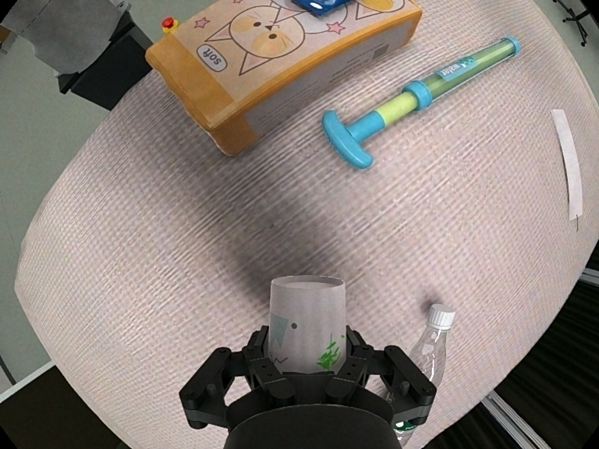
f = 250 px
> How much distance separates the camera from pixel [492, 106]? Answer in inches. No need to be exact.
Pixel [492, 106] sits about 10in away.
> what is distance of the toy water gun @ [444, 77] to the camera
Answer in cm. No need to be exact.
It's roughly 22cm from the lens.
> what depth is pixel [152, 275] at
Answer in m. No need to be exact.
Estimated at 0.26m.
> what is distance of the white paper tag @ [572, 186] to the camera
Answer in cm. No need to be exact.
About 25cm.
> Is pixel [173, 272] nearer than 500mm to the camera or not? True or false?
true
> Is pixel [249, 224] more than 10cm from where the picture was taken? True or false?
true
